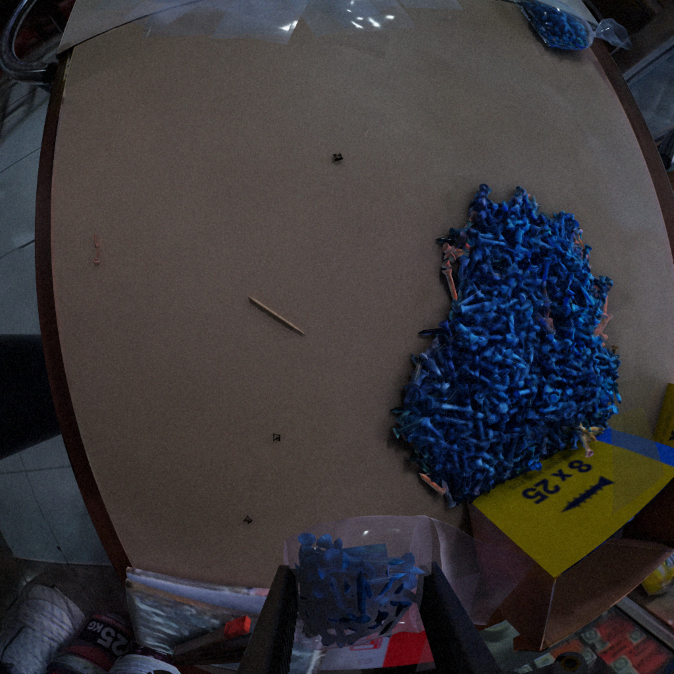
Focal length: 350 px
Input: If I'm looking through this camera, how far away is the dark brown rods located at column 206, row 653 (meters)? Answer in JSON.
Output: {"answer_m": 0.182}
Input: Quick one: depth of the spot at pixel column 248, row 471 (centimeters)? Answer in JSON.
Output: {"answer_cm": 21.7}
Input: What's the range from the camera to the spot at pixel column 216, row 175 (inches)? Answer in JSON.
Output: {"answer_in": 8.4}
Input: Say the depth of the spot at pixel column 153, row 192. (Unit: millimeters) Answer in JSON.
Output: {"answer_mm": 210}
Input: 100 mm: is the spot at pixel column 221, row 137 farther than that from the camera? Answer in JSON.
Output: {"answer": true}
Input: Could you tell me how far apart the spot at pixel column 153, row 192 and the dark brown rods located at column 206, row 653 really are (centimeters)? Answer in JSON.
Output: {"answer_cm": 35.3}
